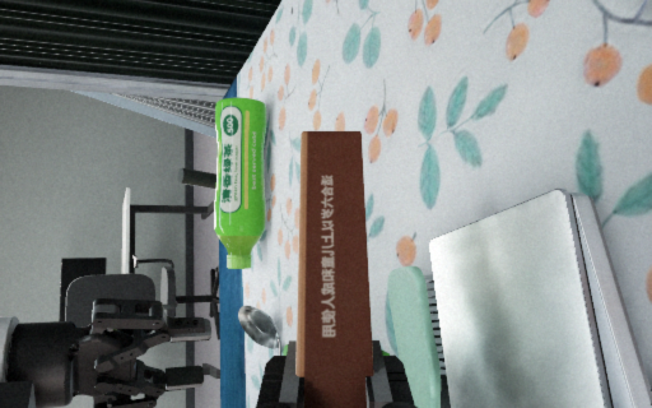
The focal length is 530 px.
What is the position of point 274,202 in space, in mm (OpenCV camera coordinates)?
(-62, -2, 641)

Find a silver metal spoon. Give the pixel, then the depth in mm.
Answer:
[247, 314], 627 mm

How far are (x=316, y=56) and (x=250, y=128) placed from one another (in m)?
0.159

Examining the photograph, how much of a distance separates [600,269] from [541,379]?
0.174ft

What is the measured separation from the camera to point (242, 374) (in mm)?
771

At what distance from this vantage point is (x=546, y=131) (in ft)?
0.816

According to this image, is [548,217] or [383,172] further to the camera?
[383,172]

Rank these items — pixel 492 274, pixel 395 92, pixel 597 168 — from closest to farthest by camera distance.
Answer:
pixel 597 168 < pixel 492 274 < pixel 395 92

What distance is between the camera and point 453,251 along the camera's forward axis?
0.282 meters

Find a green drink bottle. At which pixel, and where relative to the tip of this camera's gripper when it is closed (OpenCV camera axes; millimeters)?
(247,121), offset (-98, -158, 469)

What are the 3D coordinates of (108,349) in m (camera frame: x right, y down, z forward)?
(-0.195, 0.131, 0.478)

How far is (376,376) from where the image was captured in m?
0.160

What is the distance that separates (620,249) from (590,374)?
0.051m

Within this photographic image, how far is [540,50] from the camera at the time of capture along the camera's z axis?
0.254 metres

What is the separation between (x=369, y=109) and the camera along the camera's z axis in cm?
41.7

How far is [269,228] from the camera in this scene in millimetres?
654

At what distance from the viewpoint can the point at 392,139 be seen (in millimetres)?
382

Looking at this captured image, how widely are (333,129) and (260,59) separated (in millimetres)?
280

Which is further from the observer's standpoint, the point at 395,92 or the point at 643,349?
the point at 395,92
